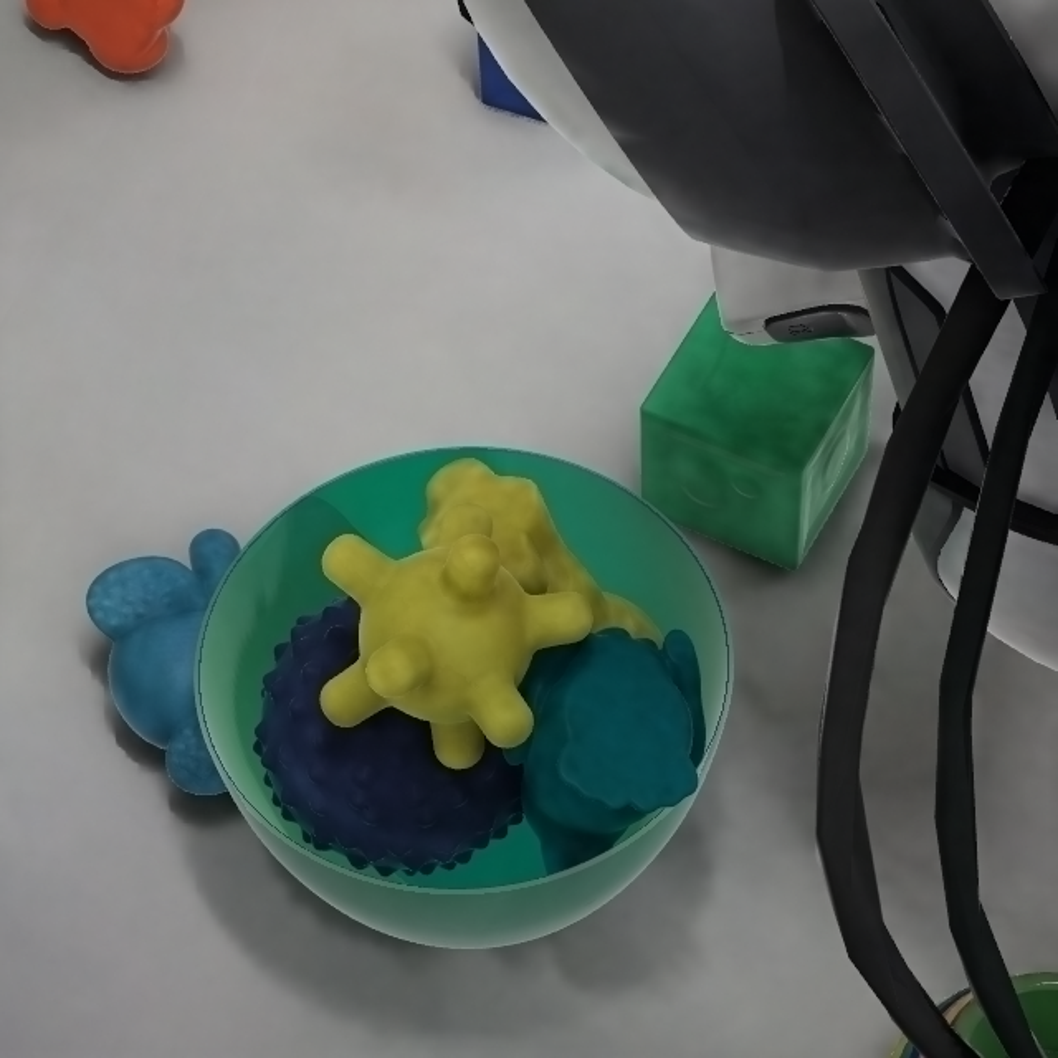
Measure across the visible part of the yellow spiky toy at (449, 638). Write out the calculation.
Physical size ≈ 6.2 cm
Edges: (322, 565), (522, 680)
Size in the image = √((522 − 322)² + (680 − 565)²) = 231 px
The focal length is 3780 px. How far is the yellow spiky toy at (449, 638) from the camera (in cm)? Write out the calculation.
Distance from the camera = focal length × physical size ÷ size in the image = 3780 × 6.2 ÷ 231 = 101.5 cm
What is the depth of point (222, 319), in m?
1.242
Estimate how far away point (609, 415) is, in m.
1.214
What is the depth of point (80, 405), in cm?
122.3
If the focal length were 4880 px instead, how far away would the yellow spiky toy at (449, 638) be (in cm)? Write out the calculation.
Distance from the camera = focal length × physical size ÷ size in the image = 4880 × 6.2 ÷ 231 = 131.0 cm
